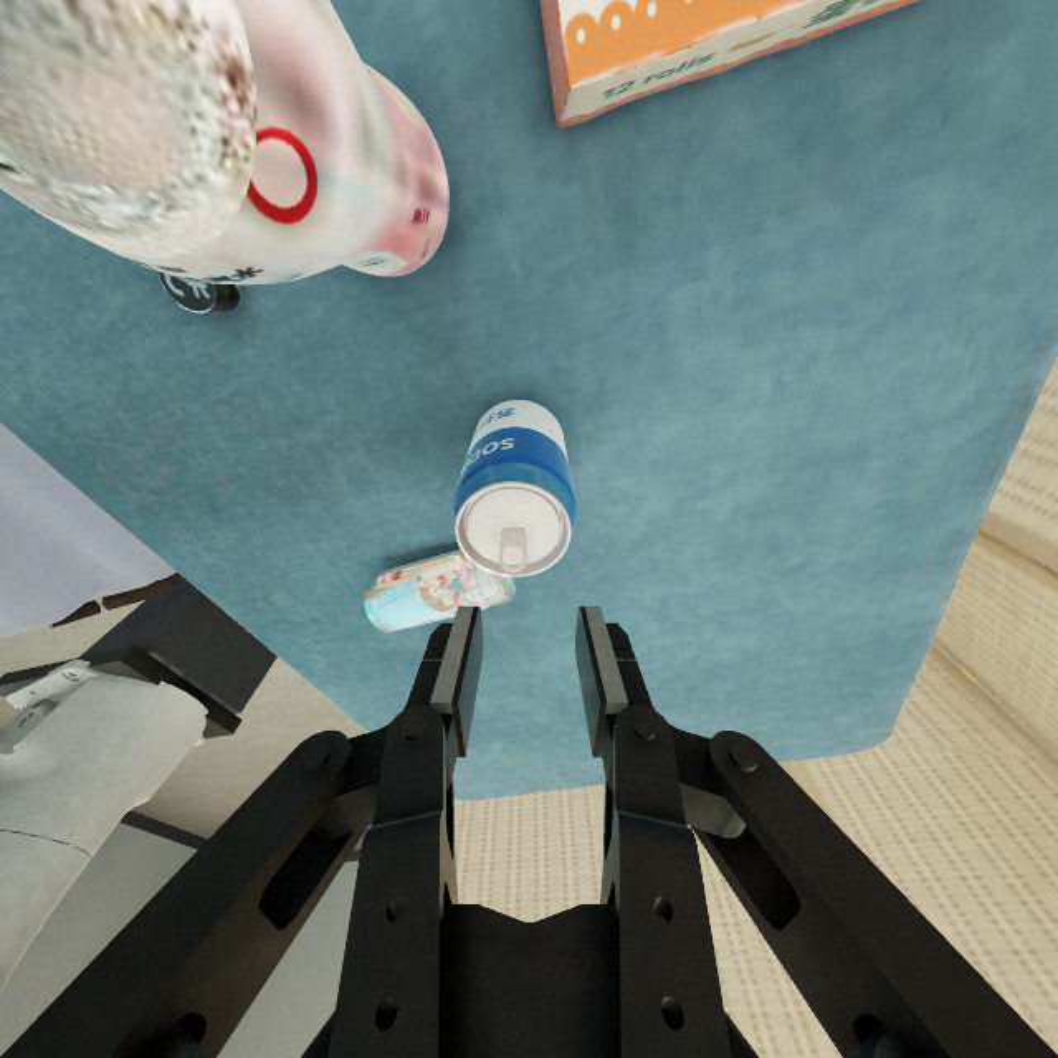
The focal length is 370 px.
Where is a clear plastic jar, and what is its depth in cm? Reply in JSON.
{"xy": [390, 607], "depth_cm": 29.8}
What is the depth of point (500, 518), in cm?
17.4
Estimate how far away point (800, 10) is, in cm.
12.8
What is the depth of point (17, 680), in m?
0.43
